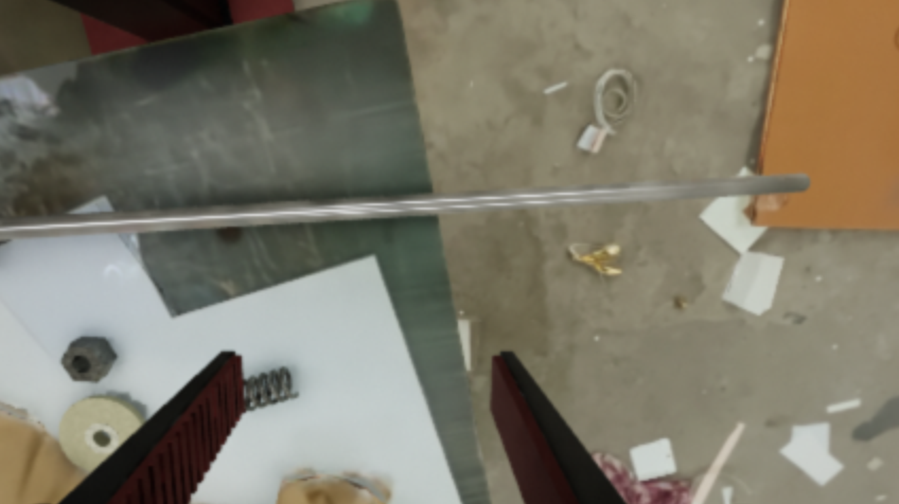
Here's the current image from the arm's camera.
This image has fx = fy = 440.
To have my jaws aim straight at the point at [444, 403], which way in my camera view: up or down? Reply in plain English.
Answer:
Go down.
The metal hex nut sideways from the fingers: how far? Reply in plain English.
Answer:
Just about 20.5 centimetres to the left.
Is the point at [397, 303] positioned to the left or right of the gripper in this frame? Reply in plain English.
Answer:
Hmm, right.
Is the gripper more to the left than the point at [329, 98] is?
Answer:
No.
gripper has to go left to reach the point at [444, 403]?
Answer:
No.
